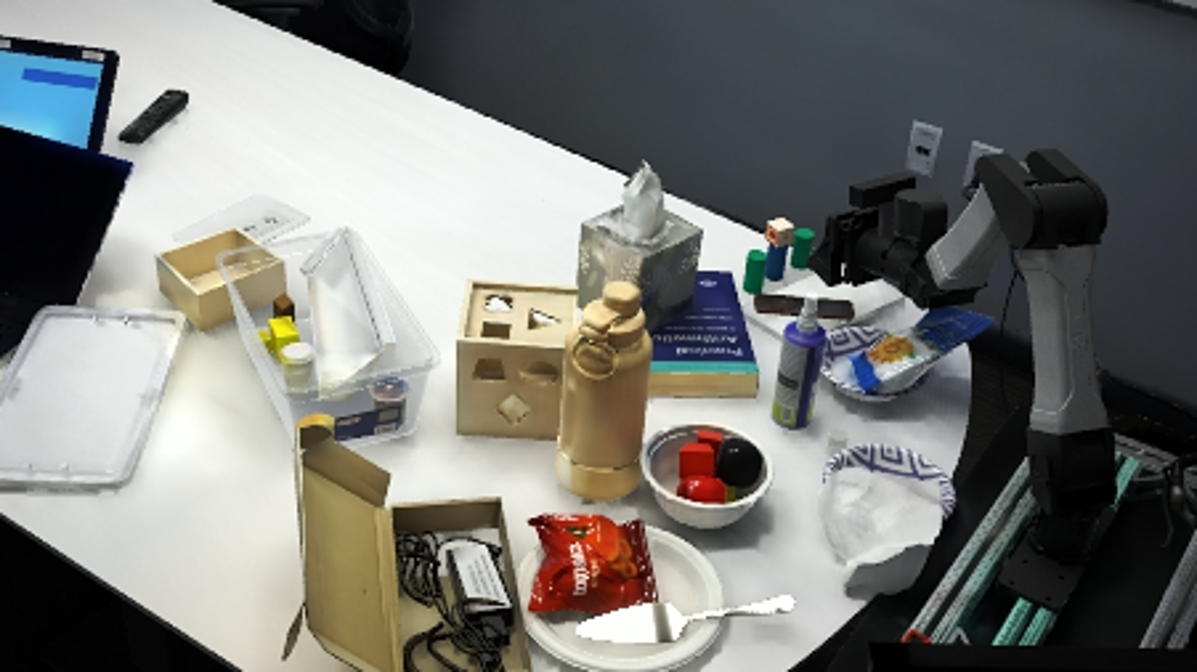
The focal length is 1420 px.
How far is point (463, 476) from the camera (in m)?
1.67
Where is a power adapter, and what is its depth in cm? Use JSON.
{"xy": [476, 564], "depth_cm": 150.5}
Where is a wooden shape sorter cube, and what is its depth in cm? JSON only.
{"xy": [508, 383], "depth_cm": 168.7}
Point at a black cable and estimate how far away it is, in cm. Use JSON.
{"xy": [423, 559], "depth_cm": 151.3}
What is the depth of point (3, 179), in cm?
197.0
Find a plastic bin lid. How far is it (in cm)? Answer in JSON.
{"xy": [35, 415], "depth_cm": 169.8}
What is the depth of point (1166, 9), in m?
2.75
